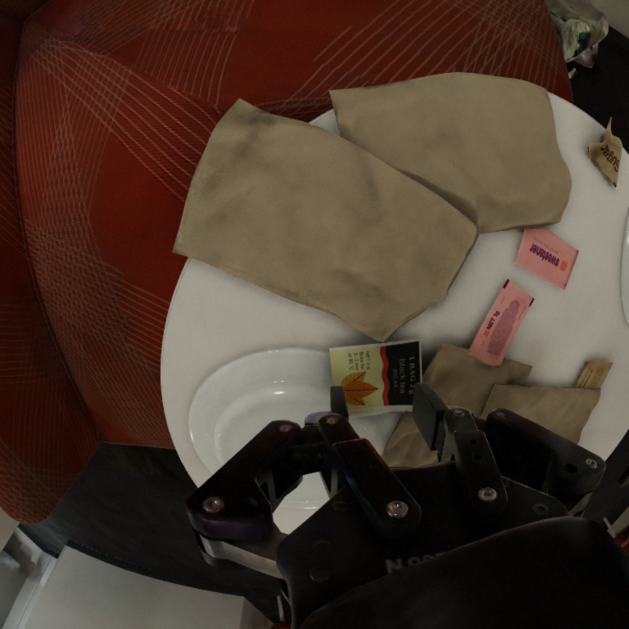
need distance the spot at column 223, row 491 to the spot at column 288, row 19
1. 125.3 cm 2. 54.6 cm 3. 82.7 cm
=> 2
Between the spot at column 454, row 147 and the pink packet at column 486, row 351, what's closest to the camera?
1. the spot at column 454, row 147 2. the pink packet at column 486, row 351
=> 1
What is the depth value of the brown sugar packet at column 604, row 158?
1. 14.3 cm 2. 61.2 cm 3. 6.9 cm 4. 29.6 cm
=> 1
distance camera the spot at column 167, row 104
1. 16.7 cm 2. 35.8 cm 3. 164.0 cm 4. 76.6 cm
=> 2
